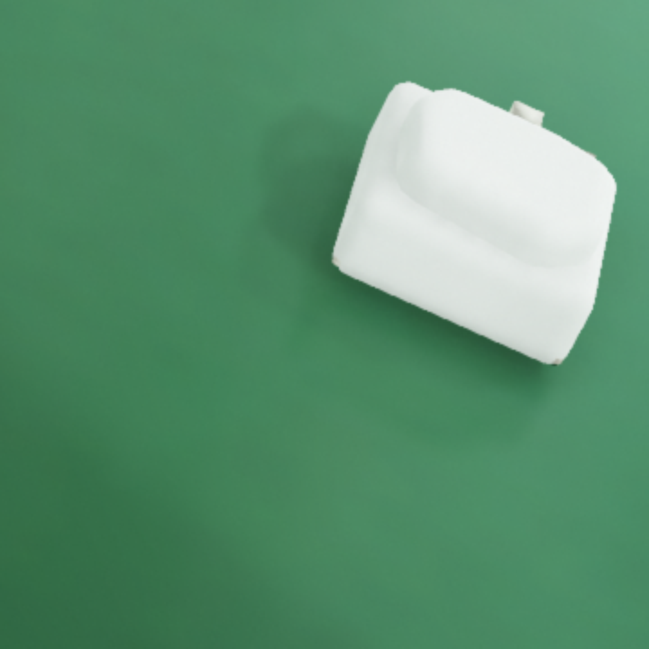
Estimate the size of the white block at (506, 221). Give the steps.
Real size: about 4.0 cm
Opposite edges: (362, 156), (601, 264)
Size in pixels = sqrt((601 - 362)^2 + (264 - 156)^2) = 262 px
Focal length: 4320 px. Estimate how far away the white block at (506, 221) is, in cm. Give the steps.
Depth = focal length * real size / size in pixels = 4320 * 4.0 / 262 = 66.0 cm
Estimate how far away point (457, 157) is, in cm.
64.9
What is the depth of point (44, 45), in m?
0.67
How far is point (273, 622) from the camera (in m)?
0.58
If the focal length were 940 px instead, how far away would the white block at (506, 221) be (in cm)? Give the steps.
Depth = focal length * real size / size in pixels = 940 * 4.0 / 262 = 14.4 cm
